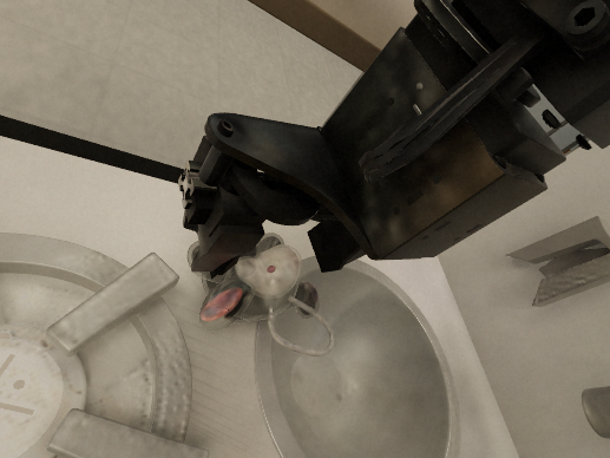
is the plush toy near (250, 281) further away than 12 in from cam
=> no
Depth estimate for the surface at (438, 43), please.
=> 2.9 in
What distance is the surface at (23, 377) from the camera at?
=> 4.3 in
